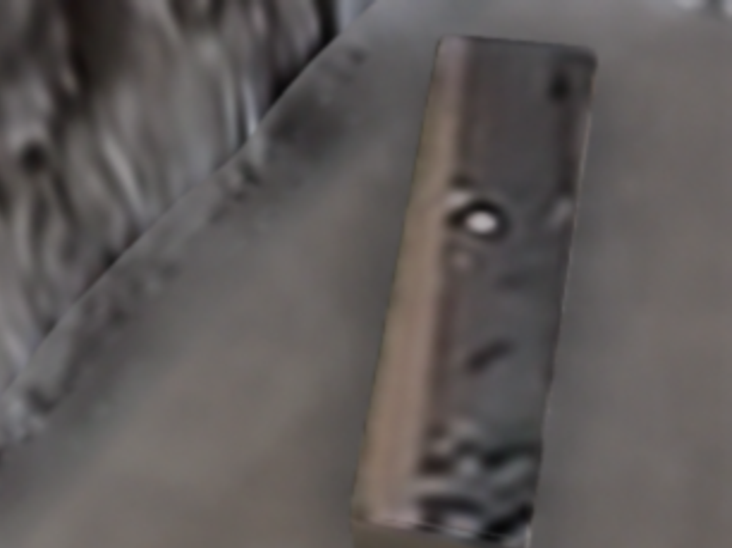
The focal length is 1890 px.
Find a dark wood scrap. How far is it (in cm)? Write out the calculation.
Position in the image: (470, 300)
Opposite edges: (390, 289), (561, 313)
Size in pixels = sqrt((561 - 390)**2 + (313 - 289)**2) = 173 px
True size ~ 3.0 cm
Distance from the camera = focal length * true size / size in pixels = 1890 * 3.0 / 173 = 32.8 cm
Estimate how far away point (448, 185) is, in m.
0.342
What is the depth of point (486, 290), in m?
0.331
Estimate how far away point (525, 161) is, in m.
0.342
